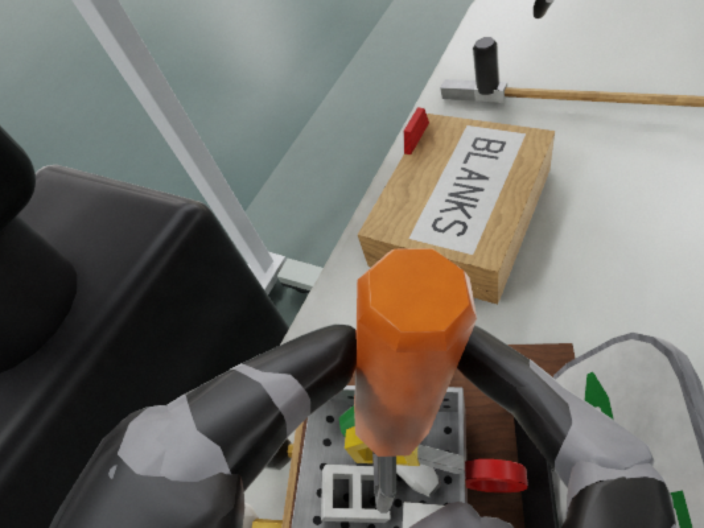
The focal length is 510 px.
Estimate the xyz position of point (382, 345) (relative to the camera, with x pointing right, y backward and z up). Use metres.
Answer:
(0.006, -0.093, -0.015)

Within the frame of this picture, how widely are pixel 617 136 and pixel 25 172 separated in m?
0.52

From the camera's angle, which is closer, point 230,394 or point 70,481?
point 230,394

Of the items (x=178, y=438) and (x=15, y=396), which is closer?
(x=178, y=438)

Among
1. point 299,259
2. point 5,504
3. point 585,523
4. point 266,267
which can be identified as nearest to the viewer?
point 585,523

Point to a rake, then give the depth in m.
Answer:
[484, 60], 0.491 m

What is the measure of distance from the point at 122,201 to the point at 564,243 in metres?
0.47

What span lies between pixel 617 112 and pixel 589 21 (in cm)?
15.8

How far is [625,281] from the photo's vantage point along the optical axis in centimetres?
38.9

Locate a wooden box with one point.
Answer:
[489, 211]

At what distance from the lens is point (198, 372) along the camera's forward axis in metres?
0.61

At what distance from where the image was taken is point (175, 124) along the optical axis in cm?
104.2

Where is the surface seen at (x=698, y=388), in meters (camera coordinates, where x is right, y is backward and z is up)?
(0.124, -0.182, -0.045)

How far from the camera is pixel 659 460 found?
185 mm

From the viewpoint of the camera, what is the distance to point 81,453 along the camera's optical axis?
1.576ft

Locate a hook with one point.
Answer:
(410, 330)

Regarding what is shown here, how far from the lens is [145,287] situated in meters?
0.51

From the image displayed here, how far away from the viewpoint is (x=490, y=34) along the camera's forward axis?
605 mm

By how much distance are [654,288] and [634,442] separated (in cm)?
34.6

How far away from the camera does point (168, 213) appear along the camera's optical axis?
55.0 centimetres
